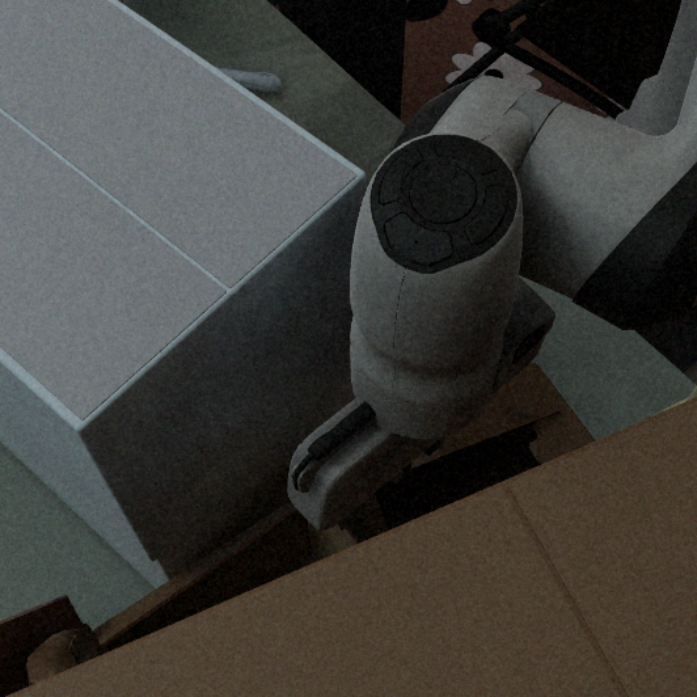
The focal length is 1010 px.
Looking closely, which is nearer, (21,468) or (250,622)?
(250,622)

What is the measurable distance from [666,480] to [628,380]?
606 millimetres

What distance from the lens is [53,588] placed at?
3.073ft

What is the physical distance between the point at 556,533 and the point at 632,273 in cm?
15.1

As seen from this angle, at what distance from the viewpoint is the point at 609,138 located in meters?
0.54

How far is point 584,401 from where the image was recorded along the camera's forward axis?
40.75 inches

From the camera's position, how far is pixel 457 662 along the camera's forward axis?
1.371 feet

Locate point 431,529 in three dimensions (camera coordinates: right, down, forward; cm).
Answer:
(3.7, 8.1, 44.8)

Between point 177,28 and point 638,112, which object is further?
point 177,28

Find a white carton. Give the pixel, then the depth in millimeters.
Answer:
(49,139), 636 millimeters

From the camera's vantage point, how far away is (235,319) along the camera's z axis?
0.60 meters

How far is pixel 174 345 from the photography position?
0.56 metres

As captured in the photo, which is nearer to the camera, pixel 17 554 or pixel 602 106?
pixel 17 554

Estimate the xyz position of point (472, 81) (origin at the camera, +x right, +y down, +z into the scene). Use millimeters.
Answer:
(68, -145, 564)

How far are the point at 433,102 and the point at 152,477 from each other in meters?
0.28

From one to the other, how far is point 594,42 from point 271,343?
1122 mm

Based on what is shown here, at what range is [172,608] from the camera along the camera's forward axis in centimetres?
83.8

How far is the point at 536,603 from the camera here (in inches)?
16.95
